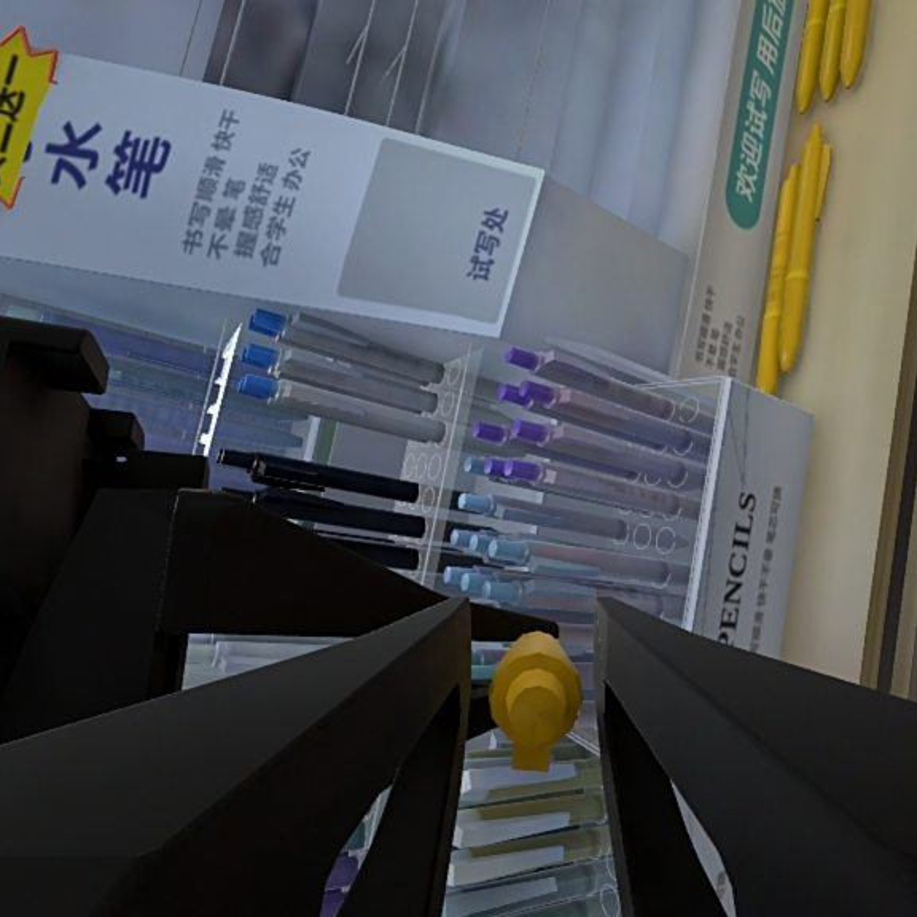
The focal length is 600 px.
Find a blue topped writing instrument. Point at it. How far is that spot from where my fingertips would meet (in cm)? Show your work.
Where the fingertips would meet: at (532, 634), depth ≈ 9.7 cm
Blue topped writing instrument: at (282, 390), depth ≈ 25.2 cm
Ahead = object depth - fingertip depth = 25.2 - 9.7 = 15.5 cm
Right of the fingertips ≈ -10.6 cm
Down from the fingertips ≈ -5.7 cm
Distance = √(ahead² + right² + down²) = √(15.5² + (-10.6)² + (-5.7)²) = 19.6 cm
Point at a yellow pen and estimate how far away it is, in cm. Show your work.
Location: (521, 690)
Edges: (488, 687), (577, 717)
Apparent size = √((577 - 488)² + (717 - 687)²) = 94 px
Physical size ≈ 1.1 cm
Distance from the camera = focal length · physical size / apparent size = 600 · 1.1 / 94 = 7.0 cm
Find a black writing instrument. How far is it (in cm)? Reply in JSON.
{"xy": [269, 500], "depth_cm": 24.9}
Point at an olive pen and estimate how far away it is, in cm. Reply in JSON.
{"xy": [562, 811], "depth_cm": 26.4}
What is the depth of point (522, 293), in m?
0.275
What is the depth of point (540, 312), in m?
0.280
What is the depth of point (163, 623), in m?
0.079
